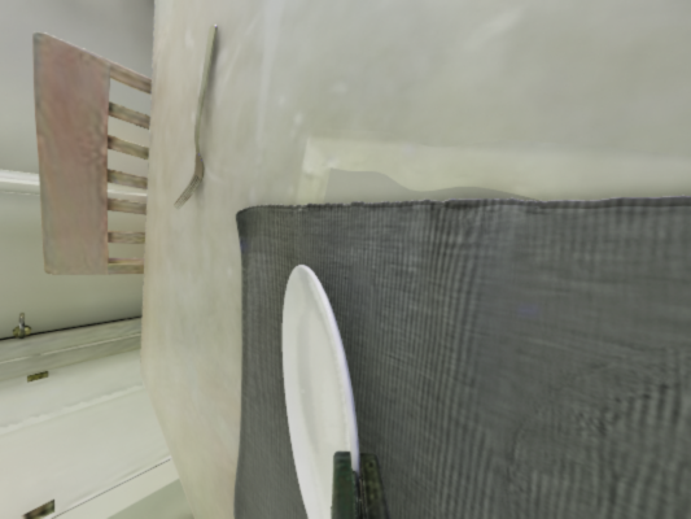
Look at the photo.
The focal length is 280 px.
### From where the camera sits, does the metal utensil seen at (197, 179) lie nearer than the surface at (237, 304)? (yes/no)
no

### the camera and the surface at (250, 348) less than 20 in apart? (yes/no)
yes

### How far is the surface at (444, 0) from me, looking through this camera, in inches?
I'd estimate 5.2 in.

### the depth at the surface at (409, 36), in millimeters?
Around 144 mm.

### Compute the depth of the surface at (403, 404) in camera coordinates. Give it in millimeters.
Estimated at 152 mm.

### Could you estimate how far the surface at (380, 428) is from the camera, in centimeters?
Estimated at 16.3 cm.

